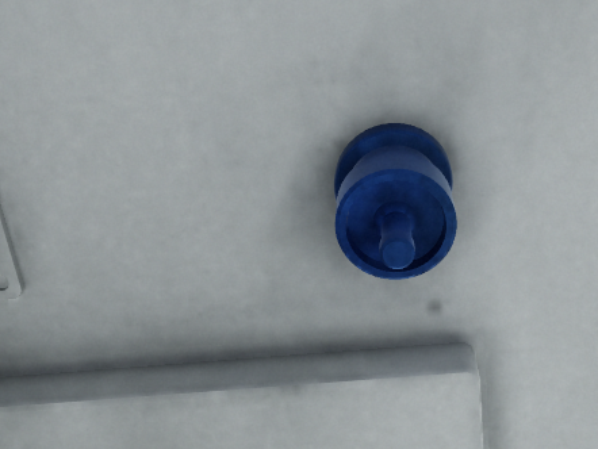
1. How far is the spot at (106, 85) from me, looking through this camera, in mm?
Roughly 126 mm from the viewpoint.
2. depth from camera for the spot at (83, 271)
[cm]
Maybe 13.5 cm.
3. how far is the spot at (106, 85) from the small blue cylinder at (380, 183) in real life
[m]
About 0.036 m.
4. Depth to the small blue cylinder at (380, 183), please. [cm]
Around 11.4 cm.
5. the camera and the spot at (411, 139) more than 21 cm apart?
No
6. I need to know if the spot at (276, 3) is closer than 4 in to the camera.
No
